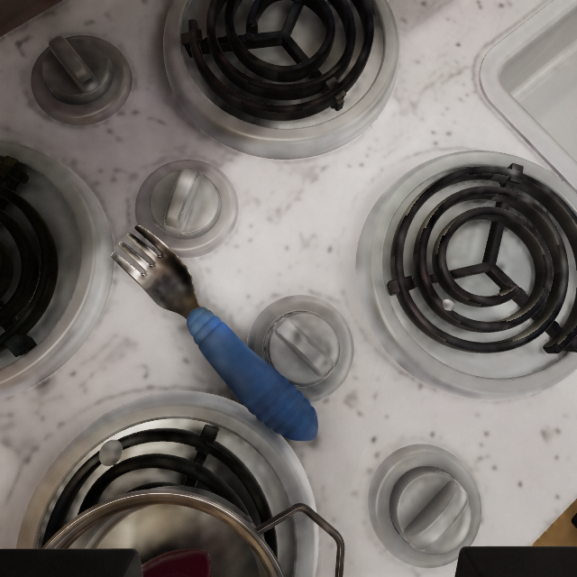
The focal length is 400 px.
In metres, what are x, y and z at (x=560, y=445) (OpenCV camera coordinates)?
(0.136, 0.079, 0.198)

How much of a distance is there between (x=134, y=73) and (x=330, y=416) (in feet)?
0.707

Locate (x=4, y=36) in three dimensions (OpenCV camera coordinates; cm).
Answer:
(-16.1, -14.3, 22.5)

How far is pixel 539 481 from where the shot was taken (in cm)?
19.5

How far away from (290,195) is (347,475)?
0.146 m

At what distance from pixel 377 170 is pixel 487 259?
0.074 meters

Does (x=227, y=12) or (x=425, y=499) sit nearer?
(x=425, y=499)

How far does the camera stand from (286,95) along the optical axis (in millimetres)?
209

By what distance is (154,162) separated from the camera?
0.707 feet

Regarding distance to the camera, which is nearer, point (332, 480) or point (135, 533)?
point (135, 533)

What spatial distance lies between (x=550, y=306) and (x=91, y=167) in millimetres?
246

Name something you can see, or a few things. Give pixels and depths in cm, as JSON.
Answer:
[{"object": "blue-handled fork", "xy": [240, 377], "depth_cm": 17.9}, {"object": "stove knob", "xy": [433, 491], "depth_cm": 18.1}]

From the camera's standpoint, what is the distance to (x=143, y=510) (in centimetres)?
16.7

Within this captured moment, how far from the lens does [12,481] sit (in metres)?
0.185

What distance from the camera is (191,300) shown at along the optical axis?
0.636 ft

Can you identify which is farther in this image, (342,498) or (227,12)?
(227,12)

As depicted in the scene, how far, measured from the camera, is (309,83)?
0.207 m

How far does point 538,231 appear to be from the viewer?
206 mm
